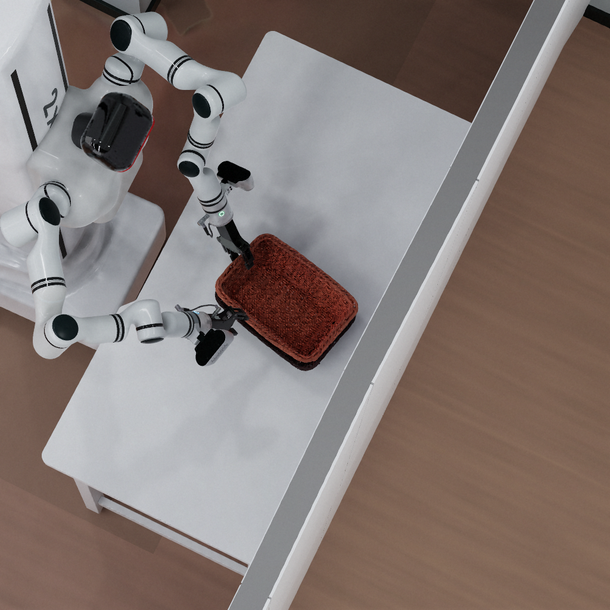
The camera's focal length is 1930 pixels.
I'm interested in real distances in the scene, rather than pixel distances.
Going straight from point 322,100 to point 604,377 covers 1.21 metres.
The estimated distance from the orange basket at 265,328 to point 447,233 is 1.22 metres.
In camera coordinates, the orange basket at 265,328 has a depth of 4.44 metres.
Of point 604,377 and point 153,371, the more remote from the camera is point 604,377.
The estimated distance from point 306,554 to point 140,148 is 0.93 metres.
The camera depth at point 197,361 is 4.14 metres.
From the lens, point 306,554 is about 4.09 metres away.
